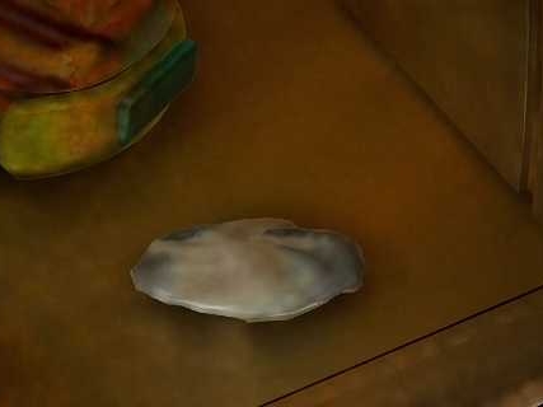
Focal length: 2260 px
### Tell me the distance from the viewpoint to point (504,330).
A) 862 mm B) 324 mm C) 528 mm D) 198 mm
C) 528 mm

### Estimate the distance between the camera and point (190,246).
A) 143 mm B) 1003 mm C) 273 mm D) 523 mm
D) 523 mm

### Could you estimate how far point (487,98) is from the camera?
A) 550 mm B) 267 mm
A) 550 mm

### How far apart, point to point, are point (162,103) and point (40,79)?
A) 176 mm B) 17 mm C) 81 mm D) 38 mm
D) 38 mm

### I'd like the distance from the camera to point (73,171).
A) 546 mm B) 1068 mm
A) 546 mm

### Give me the range from the camera to point (162,103).
A) 555 mm B) 1958 mm C) 1042 mm D) 295 mm
A) 555 mm

### In this photo, does point (40,79) lie less than 700 mm from the point the shot was taken from?
A) Yes B) No
A) Yes

